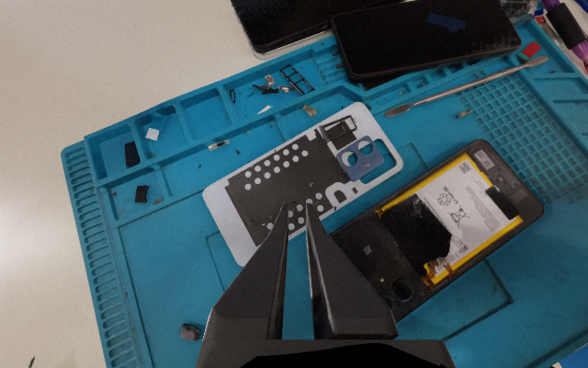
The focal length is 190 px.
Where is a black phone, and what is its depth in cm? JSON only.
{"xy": [407, 38], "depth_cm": 16.9}
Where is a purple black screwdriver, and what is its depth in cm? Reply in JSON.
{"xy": [559, 19], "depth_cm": 18.6}
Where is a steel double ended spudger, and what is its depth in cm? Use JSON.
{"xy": [486, 79], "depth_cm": 17.1}
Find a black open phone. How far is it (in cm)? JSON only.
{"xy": [398, 261], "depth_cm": 13.6}
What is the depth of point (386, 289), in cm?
13.3
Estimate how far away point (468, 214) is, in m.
0.14
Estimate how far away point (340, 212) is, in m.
0.15
